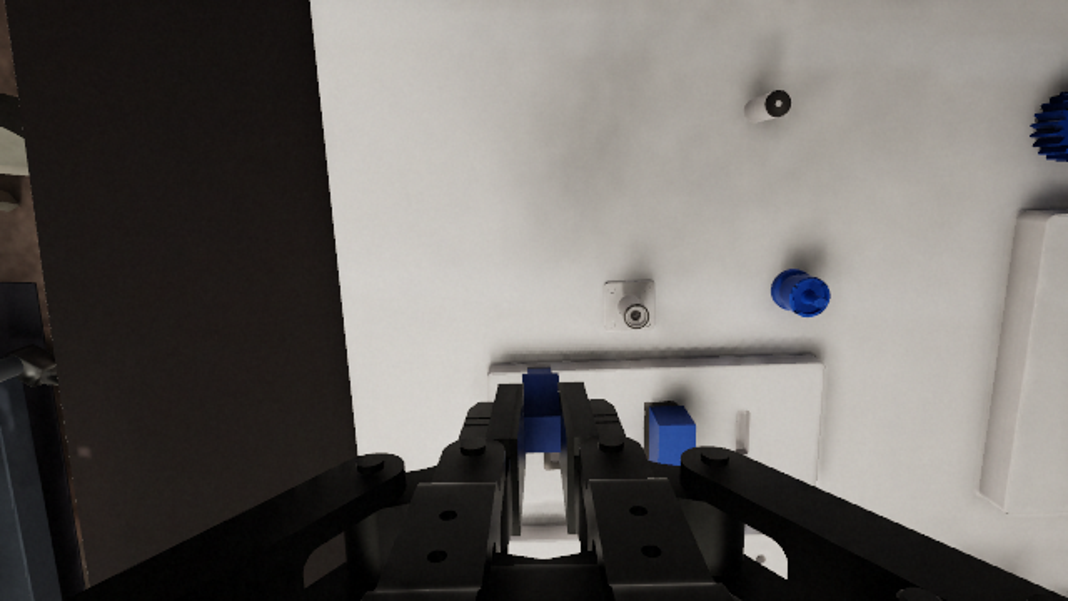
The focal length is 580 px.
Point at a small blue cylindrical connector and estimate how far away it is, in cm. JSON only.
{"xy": [810, 294], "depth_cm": 18.7}
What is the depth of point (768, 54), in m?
0.187
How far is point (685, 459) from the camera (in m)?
0.105
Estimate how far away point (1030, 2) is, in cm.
18.3
